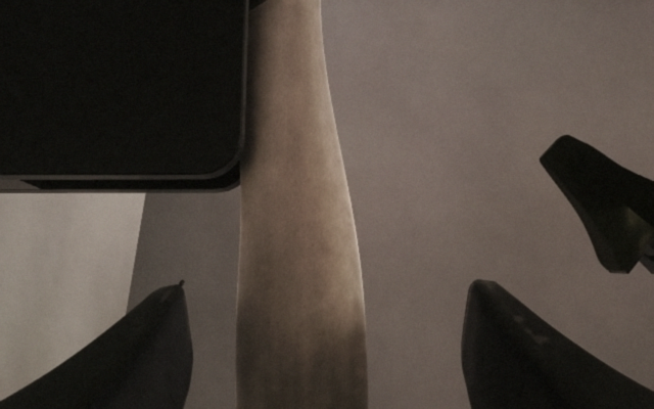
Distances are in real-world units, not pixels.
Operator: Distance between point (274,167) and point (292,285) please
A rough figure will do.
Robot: about 1 in
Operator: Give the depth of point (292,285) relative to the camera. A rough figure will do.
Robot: about 5 in
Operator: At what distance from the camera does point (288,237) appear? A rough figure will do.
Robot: about 5 in
